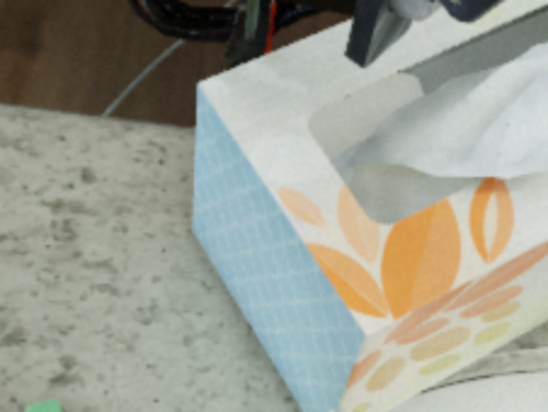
<question>Guess how far the spot at pixel (507, 372) is from the lens. I need it in millimeters. Leave out the unit.</question>
<answer>568</answer>
<question>Taking depth into account, what's the distance between the spot at pixel (192, 243) and the spot at pixel (507, 372) in millimeters? Leave out the unit.</question>
<answer>164</answer>
<question>Which one's nearer, the spot at pixel (69, 294) or the spot at pixel (299, 149)?</question>
<answer>spot at pixel (299, 149)</answer>
<question>How far from the camera would you say the spot at pixel (30, 78) is in millimeters? Leave out the unit.</question>
<answer>1620</answer>
<question>what is distance of the spot at pixel (98, 166) to the camera
I need it in millimeters. Leave out the unit.</question>
<answer>570</answer>
<question>From where this photo was taken, how far away is the spot at pixel (192, 243) in millimeters? Leave out the unit.</question>
<answer>553</answer>
<question>what is distance of the spot at pixel (95, 352) to the camera
I need it in millimeters. Leave out the unit.</question>
<answer>523</answer>
